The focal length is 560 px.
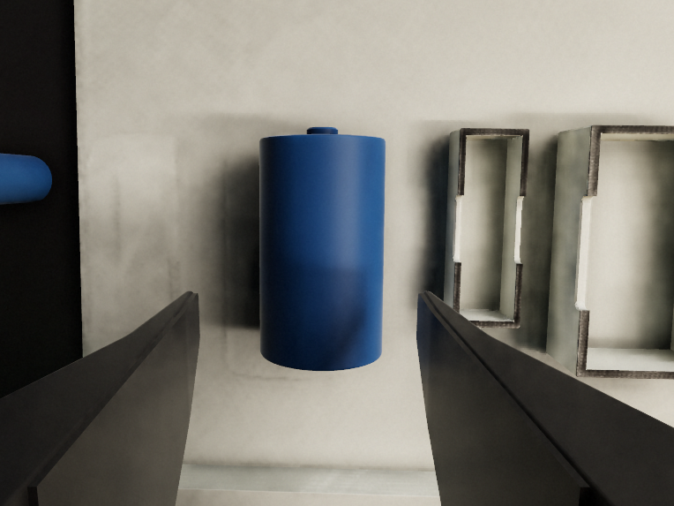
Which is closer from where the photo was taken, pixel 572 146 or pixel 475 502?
pixel 475 502

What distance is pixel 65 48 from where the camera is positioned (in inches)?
6.55

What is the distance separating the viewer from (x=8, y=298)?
6.93 inches

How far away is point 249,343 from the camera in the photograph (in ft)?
0.57

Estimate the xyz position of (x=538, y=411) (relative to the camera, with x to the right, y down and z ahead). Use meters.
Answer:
(0.026, 0.020, 0.075)

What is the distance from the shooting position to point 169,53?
16.1 cm

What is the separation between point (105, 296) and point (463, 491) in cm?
12.1

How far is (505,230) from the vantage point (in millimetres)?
167

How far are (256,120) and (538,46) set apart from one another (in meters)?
0.08

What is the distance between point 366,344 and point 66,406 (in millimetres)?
83

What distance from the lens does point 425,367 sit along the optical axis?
0.12m

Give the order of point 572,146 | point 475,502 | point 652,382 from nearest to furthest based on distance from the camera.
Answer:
point 475,502 < point 572,146 < point 652,382

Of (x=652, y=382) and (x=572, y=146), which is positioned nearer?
(x=572, y=146)

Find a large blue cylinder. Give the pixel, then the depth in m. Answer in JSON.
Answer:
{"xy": [303, 327], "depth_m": 0.138}

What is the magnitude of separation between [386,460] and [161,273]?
0.09 m

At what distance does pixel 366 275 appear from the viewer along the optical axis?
0.462 feet

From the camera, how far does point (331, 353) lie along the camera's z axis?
139mm

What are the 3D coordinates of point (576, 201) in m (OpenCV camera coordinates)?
(0.064, -0.014, 0.154)
